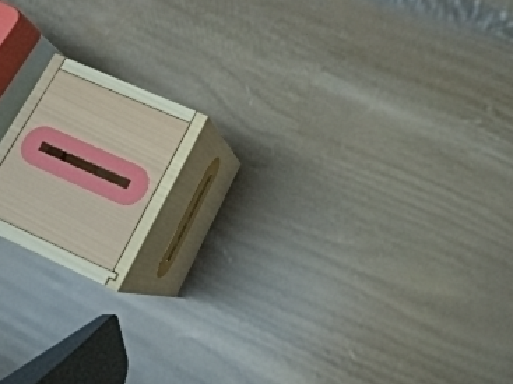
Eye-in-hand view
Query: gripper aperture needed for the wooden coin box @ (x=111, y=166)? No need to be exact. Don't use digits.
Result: Eleven centimetres
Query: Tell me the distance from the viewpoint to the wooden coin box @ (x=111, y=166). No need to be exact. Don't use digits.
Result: Twenty-five centimetres
